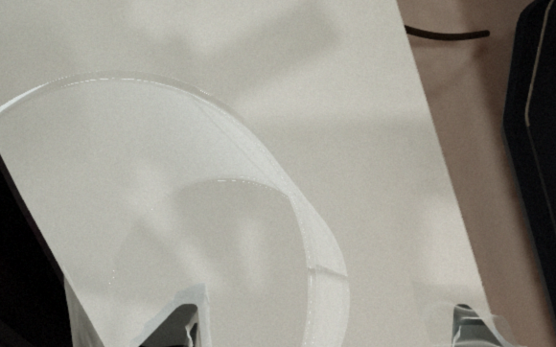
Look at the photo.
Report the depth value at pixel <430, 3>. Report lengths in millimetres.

Pixel <430, 3> sits about 1076 mm away.

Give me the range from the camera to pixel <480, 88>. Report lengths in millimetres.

1055 mm or so.

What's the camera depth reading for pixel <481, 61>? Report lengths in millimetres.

Pixel <481, 61> sits about 1058 mm away.

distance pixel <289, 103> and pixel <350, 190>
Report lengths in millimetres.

Somewhere around 40 mm.

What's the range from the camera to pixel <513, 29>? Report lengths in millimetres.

About 1054 mm from the camera.

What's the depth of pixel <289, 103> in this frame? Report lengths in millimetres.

Around 332 mm.

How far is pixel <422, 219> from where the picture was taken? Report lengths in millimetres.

The camera is 319 mm from pixel <422, 219>.

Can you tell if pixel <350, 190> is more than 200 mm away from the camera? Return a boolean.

True

